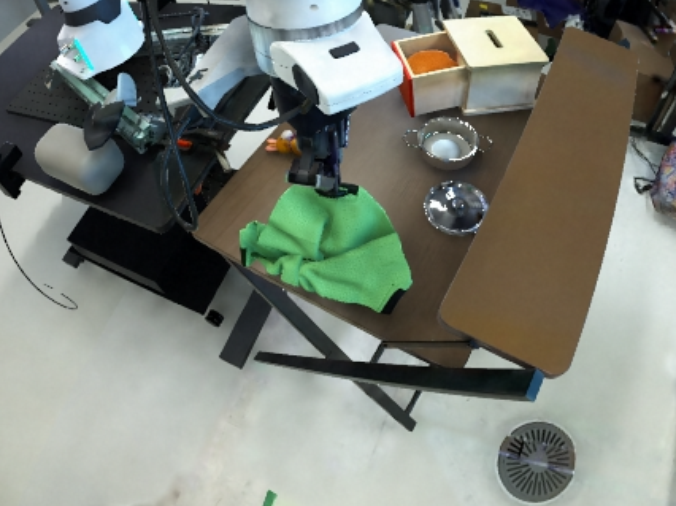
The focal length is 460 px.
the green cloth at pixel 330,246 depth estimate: 52.5 centimetres
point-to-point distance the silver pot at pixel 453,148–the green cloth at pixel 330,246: 31.5 centimetres
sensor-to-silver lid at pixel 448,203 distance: 65.3 centimetres
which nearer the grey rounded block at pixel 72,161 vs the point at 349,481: the grey rounded block at pixel 72,161
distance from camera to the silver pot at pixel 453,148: 71.1 centimetres
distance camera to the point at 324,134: 39.0 centimetres
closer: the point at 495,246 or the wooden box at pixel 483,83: the point at 495,246
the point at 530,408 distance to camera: 114.7 centimetres
